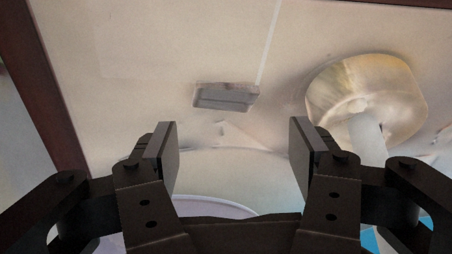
- gripper advance to level with the grey-brown rectangular block: 3.4 cm
- sideways alignment to the grey-brown rectangular block: 1.5 cm to the left
- the clear plastic bag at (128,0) left-right relation to gripper: Left
- the surface at (247,88) offset left or right of the fingertips: 0.8 cm to the right
- required lateral move for the surface at (373,105): Right
- the surface at (348,111) left/right of gripper: Right
- wrist image vertical delta from the tool axis to the grey-brown rectangular block: 1.2 cm up
